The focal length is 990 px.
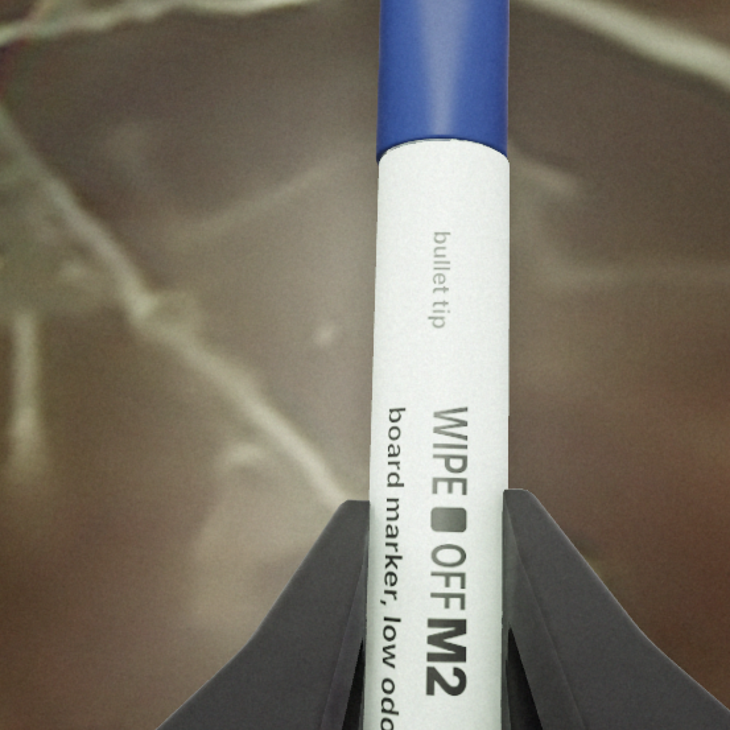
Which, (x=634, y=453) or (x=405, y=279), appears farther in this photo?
(x=634, y=453)

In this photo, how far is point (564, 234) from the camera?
0.164 m

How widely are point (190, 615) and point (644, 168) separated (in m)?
0.104

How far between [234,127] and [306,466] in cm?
6.1

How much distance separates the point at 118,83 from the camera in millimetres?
175

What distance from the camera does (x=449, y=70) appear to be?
0.368 feet

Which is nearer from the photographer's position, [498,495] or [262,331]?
[498,495]

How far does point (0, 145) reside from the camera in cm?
17.2

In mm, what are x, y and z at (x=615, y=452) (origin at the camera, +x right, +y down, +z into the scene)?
(39, 14, 153)

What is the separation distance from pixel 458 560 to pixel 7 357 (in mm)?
91

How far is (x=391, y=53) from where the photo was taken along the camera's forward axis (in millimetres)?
115

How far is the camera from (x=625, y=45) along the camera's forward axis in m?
0.174

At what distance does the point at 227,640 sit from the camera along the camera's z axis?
14.7cm

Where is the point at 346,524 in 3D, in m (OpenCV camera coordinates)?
(-0.002, 0.017, 0.103)

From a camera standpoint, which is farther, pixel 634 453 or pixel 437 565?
pixel 634 453

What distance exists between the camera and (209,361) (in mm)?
159

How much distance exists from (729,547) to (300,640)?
92 millimetres
